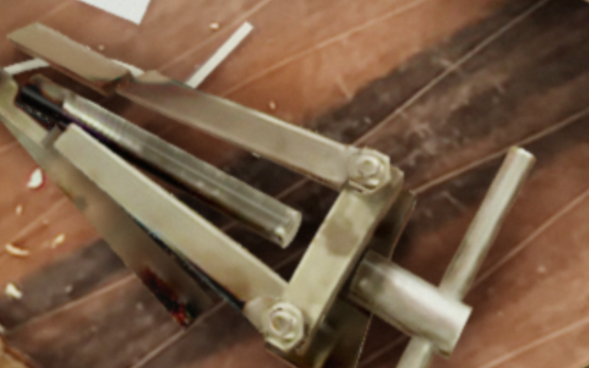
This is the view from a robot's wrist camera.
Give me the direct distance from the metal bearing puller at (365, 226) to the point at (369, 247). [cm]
about 1.5 cm

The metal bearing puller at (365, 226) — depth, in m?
about 0.264 m

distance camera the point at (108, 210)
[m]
about 0.289 m

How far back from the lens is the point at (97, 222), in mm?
about 289 mm

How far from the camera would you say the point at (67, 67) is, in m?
about 0.289 m

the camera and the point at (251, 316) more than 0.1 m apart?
yep

